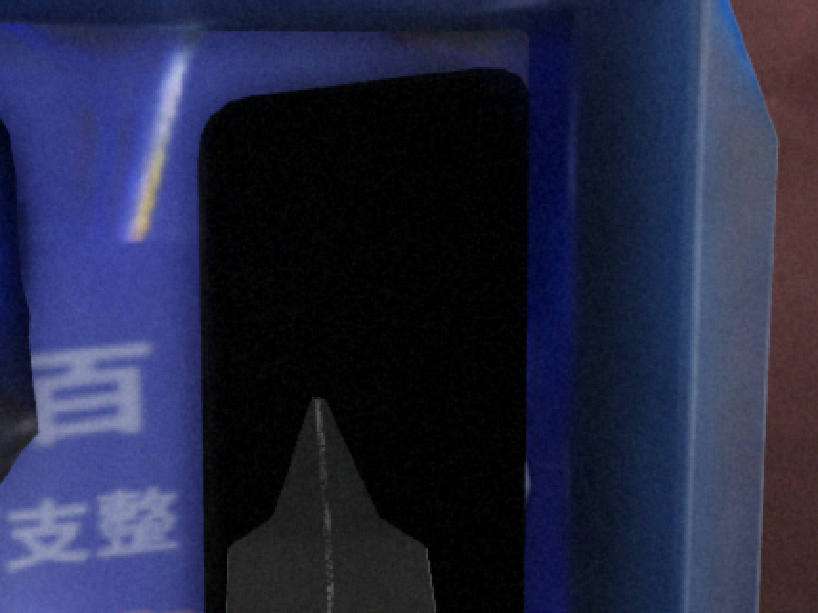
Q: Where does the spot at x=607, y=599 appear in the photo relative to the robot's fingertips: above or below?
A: below
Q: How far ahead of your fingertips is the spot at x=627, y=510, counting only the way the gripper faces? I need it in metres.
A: 0.005 meters
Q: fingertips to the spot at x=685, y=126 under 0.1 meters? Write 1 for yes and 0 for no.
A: 1
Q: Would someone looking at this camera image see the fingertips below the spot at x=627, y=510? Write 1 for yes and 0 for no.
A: 0
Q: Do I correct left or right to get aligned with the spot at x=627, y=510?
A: right
